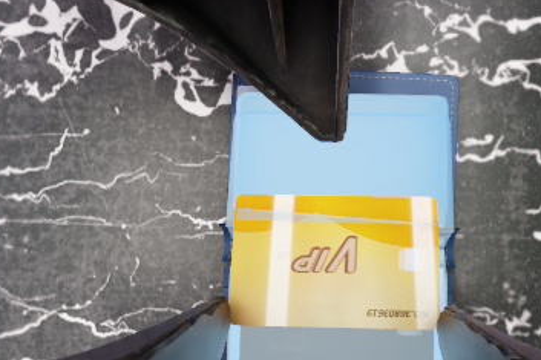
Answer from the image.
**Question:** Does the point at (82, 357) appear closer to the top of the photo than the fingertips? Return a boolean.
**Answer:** False

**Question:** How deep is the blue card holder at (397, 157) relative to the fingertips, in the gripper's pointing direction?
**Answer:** 51 millimeters

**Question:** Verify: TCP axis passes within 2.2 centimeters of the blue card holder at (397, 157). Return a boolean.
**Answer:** False

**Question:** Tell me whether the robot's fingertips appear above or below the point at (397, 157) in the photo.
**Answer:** Below

